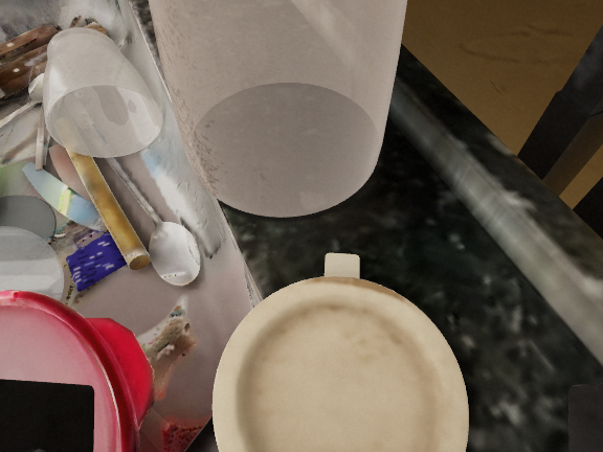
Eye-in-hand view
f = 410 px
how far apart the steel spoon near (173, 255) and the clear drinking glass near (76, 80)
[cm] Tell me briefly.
Around 15.0 cm, point to point.
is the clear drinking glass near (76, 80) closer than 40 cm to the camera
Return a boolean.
True
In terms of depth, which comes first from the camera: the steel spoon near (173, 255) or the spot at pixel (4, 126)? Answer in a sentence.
Pretty sure it's the steel spoon near (173, 255).
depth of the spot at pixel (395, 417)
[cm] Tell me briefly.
12.6 cm from the camera.
